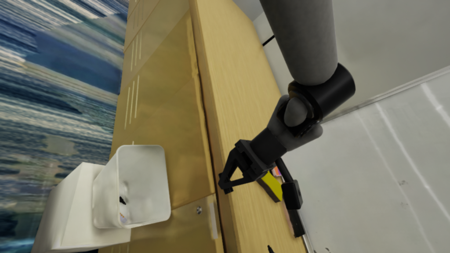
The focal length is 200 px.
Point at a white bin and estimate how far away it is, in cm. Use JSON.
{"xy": [140, 191], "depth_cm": 67.6}
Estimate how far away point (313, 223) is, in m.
0.60
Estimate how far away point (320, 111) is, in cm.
24.3
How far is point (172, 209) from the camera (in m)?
0.61
